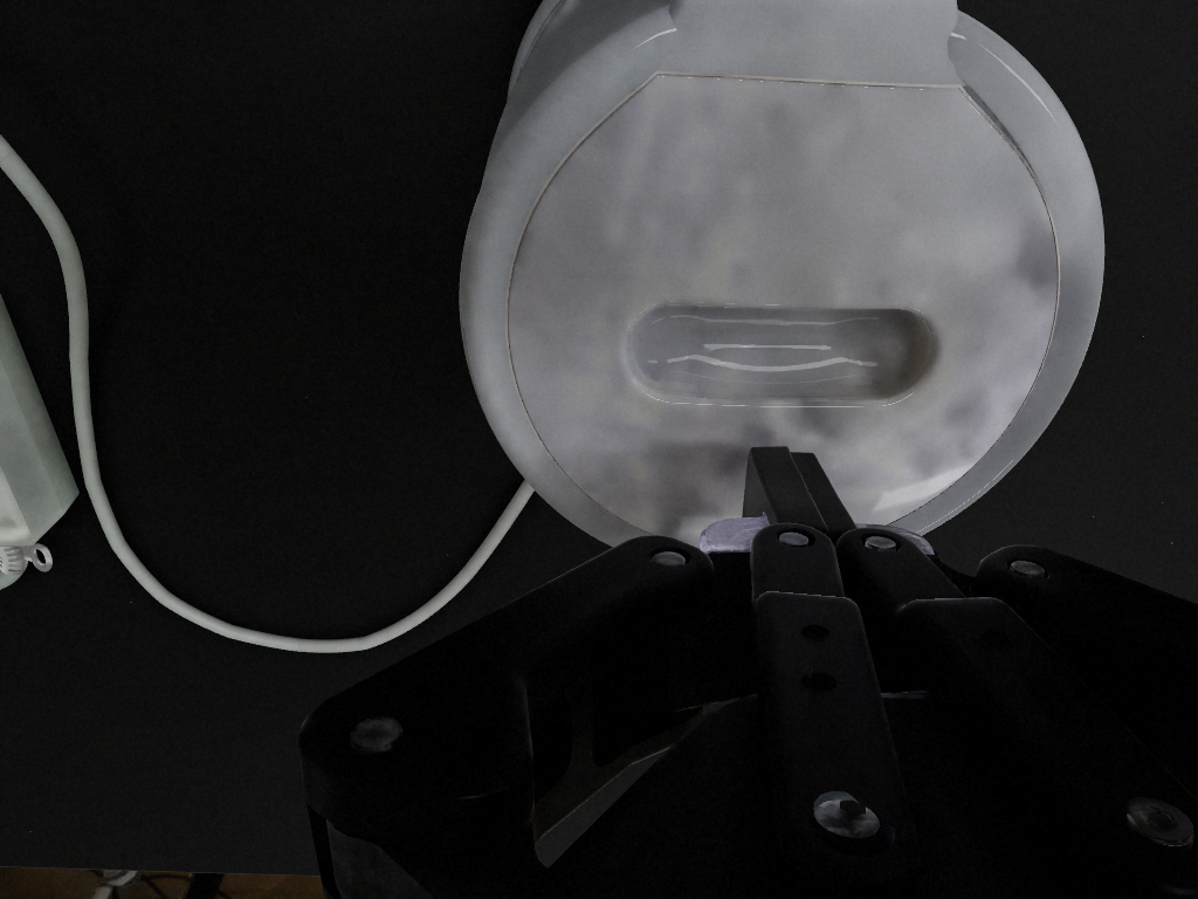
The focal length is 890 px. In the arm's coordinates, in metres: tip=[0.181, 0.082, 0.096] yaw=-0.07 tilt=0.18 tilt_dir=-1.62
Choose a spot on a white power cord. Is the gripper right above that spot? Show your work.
White power cord: pixel (23, 178)
Spot straight below the gripper: (767, 467)
Offset right in the image ~ -0.218 m
Offset up in the image ~ 0.022 m
Image right, in the arm's axes = (cos(yaw), sin(yaw)) = (cos(-0.07), sin(-0.07)) = (0.998, -0.070)
Image up, in the arm's axes = (-sin(yaw), cos(yaw)) = (0.070, 0.998)
Move = offset right * image right + offset up * image up = -0.218 * (0.998, -0.070) + 0.022 * (0.070, 0.998) = (-0.216, 0.037) m
Goal = tip + move = (0.181, 0.082) + (-0.216, 0.037) = (-0.035, 0.119) m
Length of the move = sqrt((-0.216)**2 + 0.037**2) = 0.219 m
Lined up (within 0.02 m)? 0.219 >= 0.02, so no
